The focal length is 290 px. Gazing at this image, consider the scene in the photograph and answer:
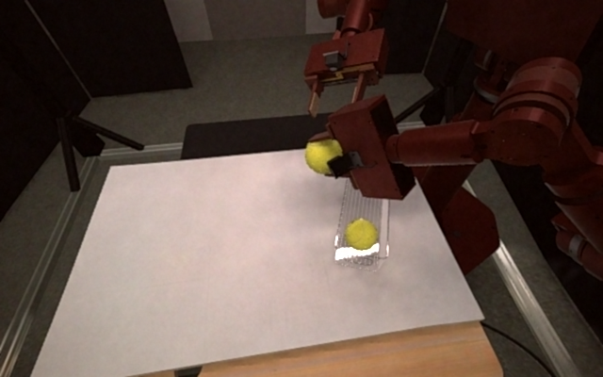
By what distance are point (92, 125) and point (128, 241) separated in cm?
134.2

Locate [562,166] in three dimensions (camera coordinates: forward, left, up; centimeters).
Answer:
(29.7, -27.2, 2.3)

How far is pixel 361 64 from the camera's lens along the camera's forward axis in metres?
0.485

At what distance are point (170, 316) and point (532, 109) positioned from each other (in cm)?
61.5

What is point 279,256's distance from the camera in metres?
0.607

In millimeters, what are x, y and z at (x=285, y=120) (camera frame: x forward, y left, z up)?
(1168, 68, 280)

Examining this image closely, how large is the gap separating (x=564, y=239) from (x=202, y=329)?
2.034ft

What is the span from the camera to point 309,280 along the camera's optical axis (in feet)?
1.886

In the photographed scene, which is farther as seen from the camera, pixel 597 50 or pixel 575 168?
pixel 597 50

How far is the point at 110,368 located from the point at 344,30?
728 mm

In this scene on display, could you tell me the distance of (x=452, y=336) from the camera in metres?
0.528

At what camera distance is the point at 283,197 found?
0.703 metres

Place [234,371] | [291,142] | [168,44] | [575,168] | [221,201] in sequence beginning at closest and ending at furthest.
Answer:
[575,168]
[234,371]
[221,201]
[291,142]
[168,44]

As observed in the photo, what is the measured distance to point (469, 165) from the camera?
2.967 feet

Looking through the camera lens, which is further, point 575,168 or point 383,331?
point 383,331

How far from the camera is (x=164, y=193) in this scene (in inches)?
27.98

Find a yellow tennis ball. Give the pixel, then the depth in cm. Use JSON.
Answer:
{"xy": [358, 237], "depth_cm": 56.5}

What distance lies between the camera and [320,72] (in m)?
0.525
